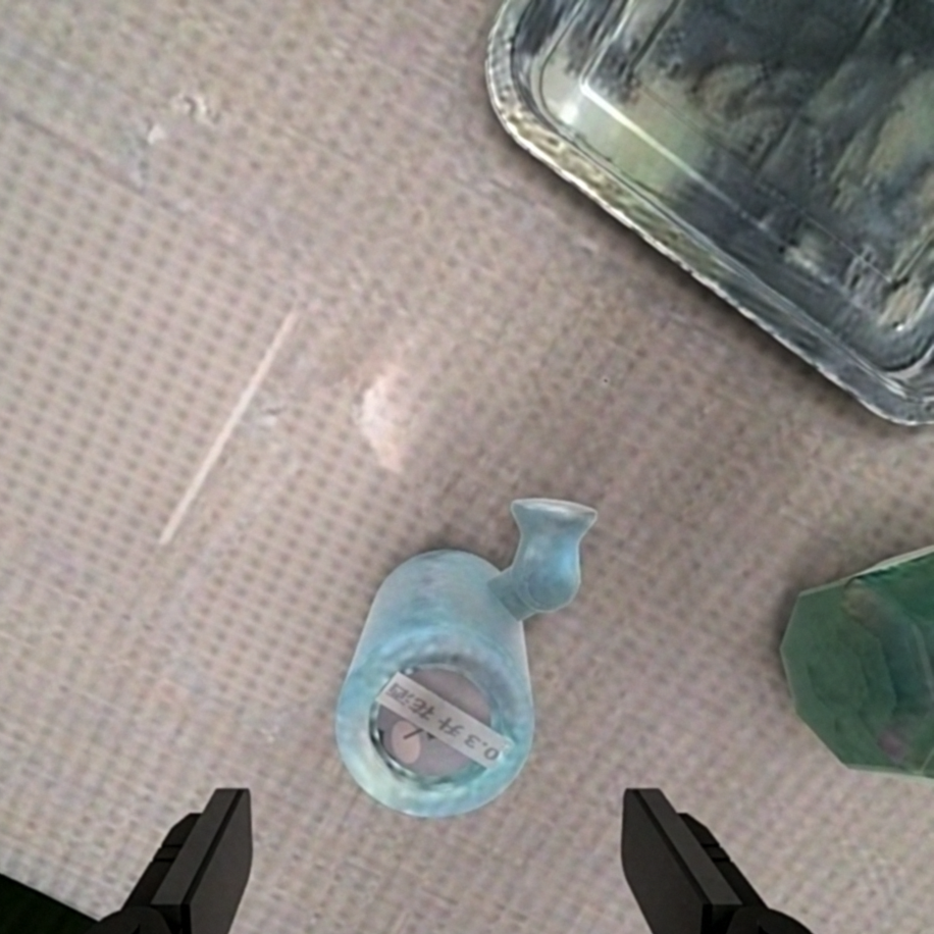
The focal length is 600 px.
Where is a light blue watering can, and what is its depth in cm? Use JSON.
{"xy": [430, 634], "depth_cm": 18.7}
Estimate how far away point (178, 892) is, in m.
0.103
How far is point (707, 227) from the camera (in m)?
0.259
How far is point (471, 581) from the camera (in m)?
0.239
